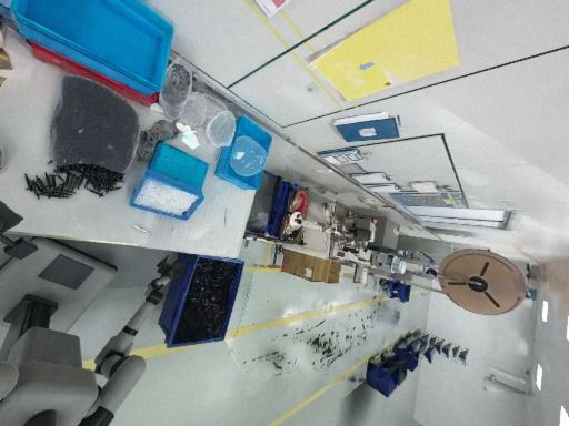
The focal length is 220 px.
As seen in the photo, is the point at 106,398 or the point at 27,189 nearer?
the point at 106,398

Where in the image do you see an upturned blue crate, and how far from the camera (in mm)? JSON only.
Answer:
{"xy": [166, 158], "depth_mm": 944}

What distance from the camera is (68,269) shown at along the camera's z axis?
131.9 centimetres

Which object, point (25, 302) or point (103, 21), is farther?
point (25, 302)

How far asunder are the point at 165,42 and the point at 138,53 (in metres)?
0.108

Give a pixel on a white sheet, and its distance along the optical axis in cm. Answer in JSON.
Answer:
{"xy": [186, 138], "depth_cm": 105.9}

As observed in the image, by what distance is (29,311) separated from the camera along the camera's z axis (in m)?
1.089

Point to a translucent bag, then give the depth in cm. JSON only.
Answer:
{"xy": [243, 154], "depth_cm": 120.6}

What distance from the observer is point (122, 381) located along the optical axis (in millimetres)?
705

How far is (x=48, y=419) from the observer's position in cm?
52.6

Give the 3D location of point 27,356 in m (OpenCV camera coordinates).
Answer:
(-0.772, 0.432, 0.650)

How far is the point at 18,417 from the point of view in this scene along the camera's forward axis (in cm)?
51.4

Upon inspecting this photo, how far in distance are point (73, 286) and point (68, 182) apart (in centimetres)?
95.7

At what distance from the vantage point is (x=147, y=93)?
0.836m

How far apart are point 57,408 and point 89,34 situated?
1.110 meters

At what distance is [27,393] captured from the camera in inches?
20.61

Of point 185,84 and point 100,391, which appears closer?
point 100,391

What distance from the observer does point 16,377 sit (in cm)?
48.2

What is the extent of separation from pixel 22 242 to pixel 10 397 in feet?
1.191

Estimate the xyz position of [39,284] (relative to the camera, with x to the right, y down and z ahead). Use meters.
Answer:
(-1.408, 0.412, 1.245)
